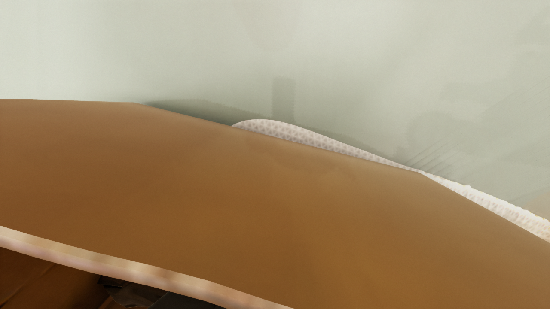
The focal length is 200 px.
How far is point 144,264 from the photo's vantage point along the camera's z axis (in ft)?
0.068

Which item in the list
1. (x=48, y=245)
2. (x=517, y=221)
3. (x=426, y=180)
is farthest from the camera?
(x=517, y=221)

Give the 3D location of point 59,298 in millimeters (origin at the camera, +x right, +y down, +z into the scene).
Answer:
(-100, 67, 92)

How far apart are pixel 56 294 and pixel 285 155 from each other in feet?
0.397

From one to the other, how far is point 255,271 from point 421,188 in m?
0.079

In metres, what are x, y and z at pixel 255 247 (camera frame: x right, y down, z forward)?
(-0.003, 0.013, 0.027)

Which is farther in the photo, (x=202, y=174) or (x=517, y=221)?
(x=517, y=221)

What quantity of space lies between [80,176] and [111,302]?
15.4 cm

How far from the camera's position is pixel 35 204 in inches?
0.95

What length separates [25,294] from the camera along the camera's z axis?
0.248ft

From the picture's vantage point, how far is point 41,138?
4.0cm

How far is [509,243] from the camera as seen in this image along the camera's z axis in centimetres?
4.7

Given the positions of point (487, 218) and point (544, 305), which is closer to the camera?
point (544, 305)

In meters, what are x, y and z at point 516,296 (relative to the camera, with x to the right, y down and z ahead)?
(0.037, 0.022, 0.030)

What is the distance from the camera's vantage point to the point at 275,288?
0.022 meters

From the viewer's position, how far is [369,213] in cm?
4.5

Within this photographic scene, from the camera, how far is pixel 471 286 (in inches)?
1.18

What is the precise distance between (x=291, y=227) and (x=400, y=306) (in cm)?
1.7

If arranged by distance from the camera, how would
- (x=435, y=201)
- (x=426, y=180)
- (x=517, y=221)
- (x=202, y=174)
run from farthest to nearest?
(x=517, y=221), (x=426, y=180), (x=435, y=201), (x=202, y=174)

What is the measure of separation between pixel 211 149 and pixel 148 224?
37 mm

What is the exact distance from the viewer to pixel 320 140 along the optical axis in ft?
0.352

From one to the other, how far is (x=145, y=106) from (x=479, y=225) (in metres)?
0.137

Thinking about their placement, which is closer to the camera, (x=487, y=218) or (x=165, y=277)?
(x=165, y=277)
